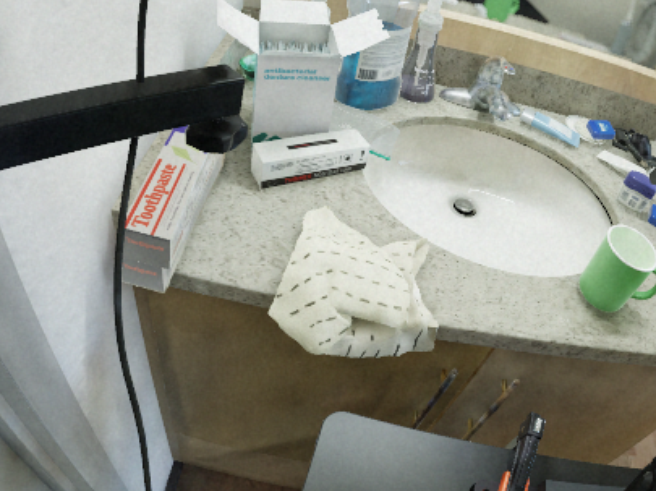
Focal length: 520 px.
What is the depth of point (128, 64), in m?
0.486
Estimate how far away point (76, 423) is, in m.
0.477
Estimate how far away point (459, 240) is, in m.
0.804
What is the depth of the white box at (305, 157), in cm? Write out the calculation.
Physical span: about 16.0 cm
Edge pixels: (251, 167), (369, 147)
Span in pixels = sqrt((369 - 251)^2 + (167 - 147)^2) = 120 px
Distance from the camera = focal length * physical span / span in pixels = 520 * 16.0 / 120 = 69.3 cm
